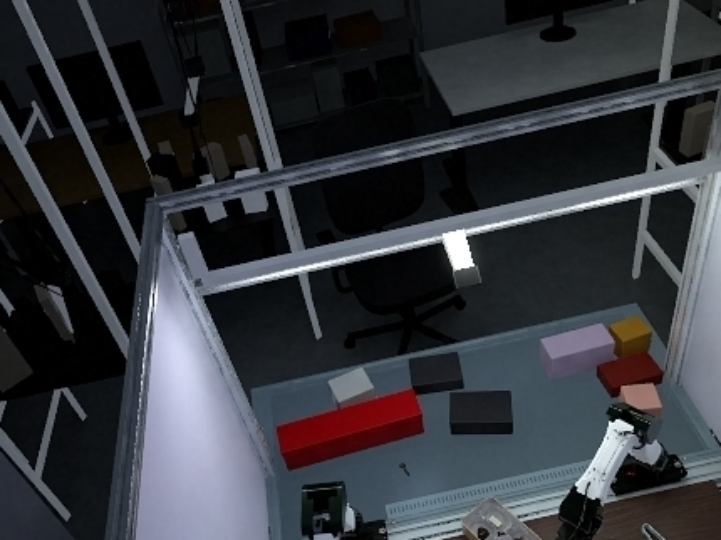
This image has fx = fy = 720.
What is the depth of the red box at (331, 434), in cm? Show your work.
Physical size ≈ 42.1 cm
Edges: (280, 449), (420, 410)
Apparent size = √((420 - 280)² + (449 - 410)²) = 145 px
Depth = focal length · physical size / apparent size = 720 · 42.1 / 145 = 209.0 cm
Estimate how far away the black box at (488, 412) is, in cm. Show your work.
Physical size ≈ 18.1 cm
Edges: (449, 412), (513, 412)
Apparent size = 513 - 449 = 64 px
Depth = focal length · physical size / apparent size = 720 · 18.1 / 64 = 203.6 cm
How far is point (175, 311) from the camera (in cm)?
155.0
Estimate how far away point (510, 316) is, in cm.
350.3
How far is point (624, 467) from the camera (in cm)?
191.8
